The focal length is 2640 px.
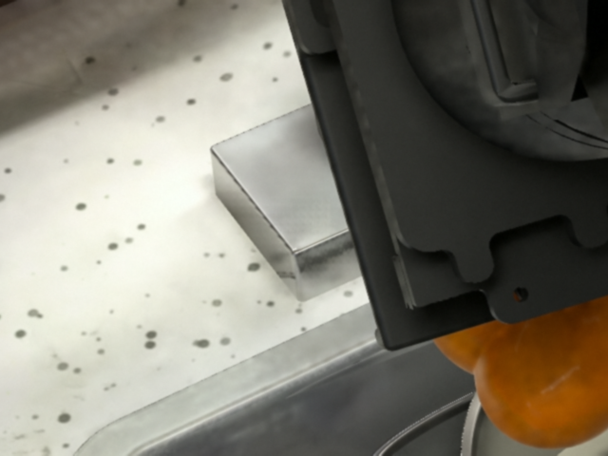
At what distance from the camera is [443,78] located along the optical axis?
15.86 inches

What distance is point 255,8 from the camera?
0.761m

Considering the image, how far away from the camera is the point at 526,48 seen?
10.99 inches

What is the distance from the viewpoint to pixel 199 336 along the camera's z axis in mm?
667

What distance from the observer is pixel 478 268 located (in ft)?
1.383

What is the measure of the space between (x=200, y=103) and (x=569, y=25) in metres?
0.474

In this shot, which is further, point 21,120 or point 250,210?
point 21,120

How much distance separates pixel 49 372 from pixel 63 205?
0.062 m

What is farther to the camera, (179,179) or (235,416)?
(179,179)

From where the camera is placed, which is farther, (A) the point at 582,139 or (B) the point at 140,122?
(B) the point at 140,122

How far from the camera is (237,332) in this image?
26.23 inches

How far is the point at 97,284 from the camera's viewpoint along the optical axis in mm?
685

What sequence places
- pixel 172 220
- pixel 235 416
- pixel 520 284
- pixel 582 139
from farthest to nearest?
pixel 172 220, pixel 235 416, pixel 520 284, pixel 582 139

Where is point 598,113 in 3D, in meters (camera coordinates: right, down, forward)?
(0.032, -0.012, 0.287)

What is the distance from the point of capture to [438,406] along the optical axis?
675 mm

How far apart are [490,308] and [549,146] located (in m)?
0.042

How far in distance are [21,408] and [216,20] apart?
0.154 meters

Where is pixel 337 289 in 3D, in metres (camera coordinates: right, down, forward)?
(0.009, 0.016, 0.674)

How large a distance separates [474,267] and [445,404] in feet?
0.751

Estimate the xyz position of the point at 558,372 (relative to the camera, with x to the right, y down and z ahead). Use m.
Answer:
(0.048, 0.027, 0.500)

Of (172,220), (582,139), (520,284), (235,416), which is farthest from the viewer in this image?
(172,220)

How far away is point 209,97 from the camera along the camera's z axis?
2.409 ft

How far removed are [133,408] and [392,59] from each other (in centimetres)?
24.8
